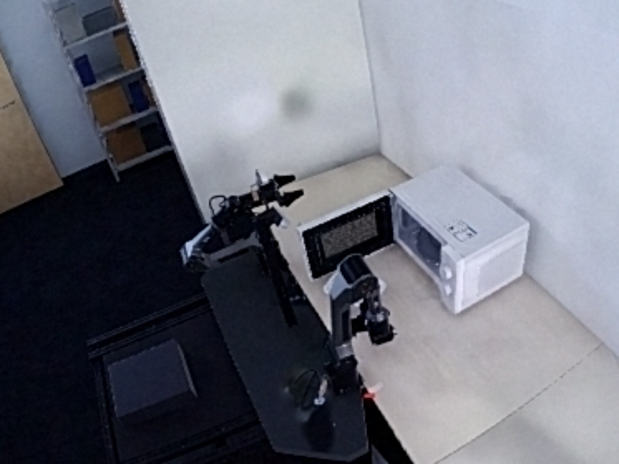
**Question:** Looking at this photo, is the white microwave located at (493, 247) or the point at (336, 203) farther from where the picture was taken?
**Answer:** the point at (336, 203)

**Question:** Estimate how far the white microwave located at (493, 247) lies from the point at (336, 203) in the physical scene.
**Answer:** about 3ft

**Question:** i need the depth for the point at (263, 411)
**Answer:** about 4ft

**Question:** Is the point at (511, 315) more than 10ft from where the picture was taken? Return a boolean.
**Answer:** false

**Question:** How far does the camera sit from the point at (520, 224)?
**Answer:** about 5ft

**Question:** From the camera, how far is the point at (465, 391)?
**Answer:** about 4ft

